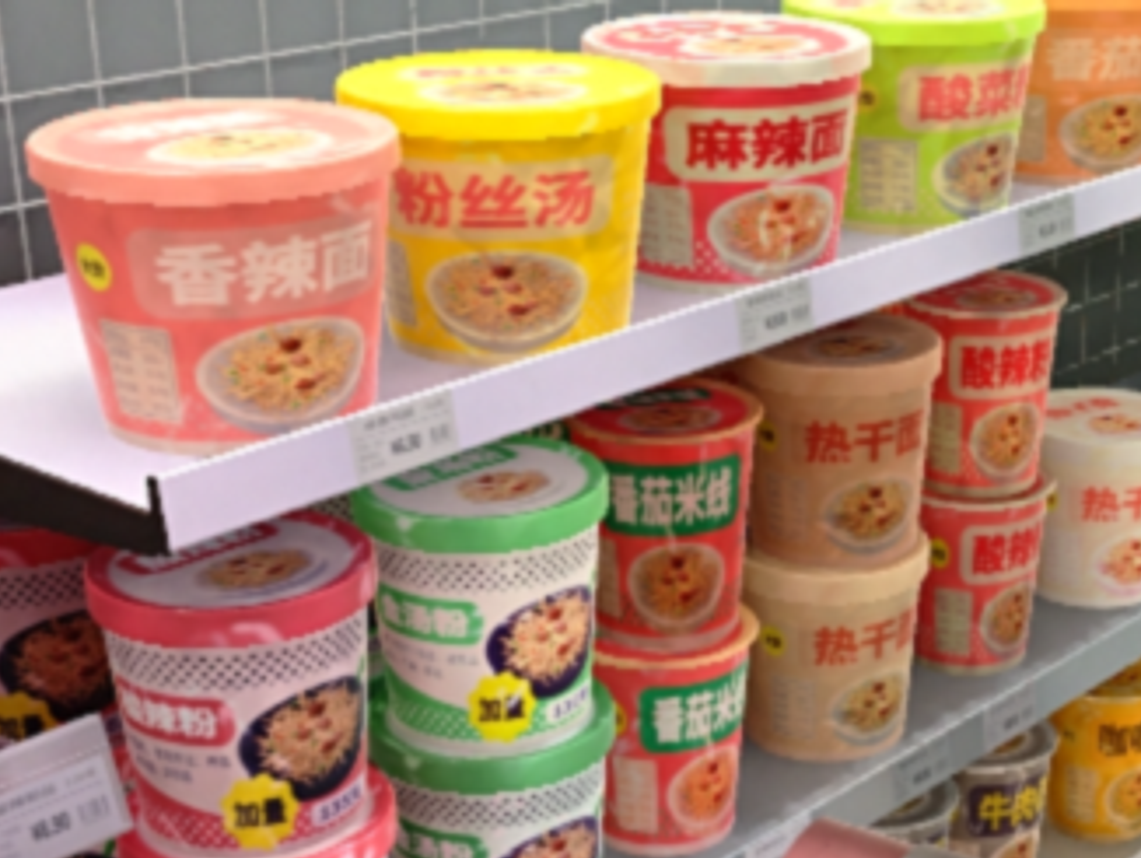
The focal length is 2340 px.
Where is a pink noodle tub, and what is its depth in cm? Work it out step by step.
Pixel: (183, 334)
Opposite edges: (66, 276), (385, 276)
Size in pixels = 385 − 66 = 319 px
True size ≈ 11.4 cm
Distance from the camera = focal length × true size / size in pixels = 2340 × 11.4 / 319 = 83.6 cm
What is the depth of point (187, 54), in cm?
113.7
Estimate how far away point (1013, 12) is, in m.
1.172
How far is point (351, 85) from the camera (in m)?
0.961
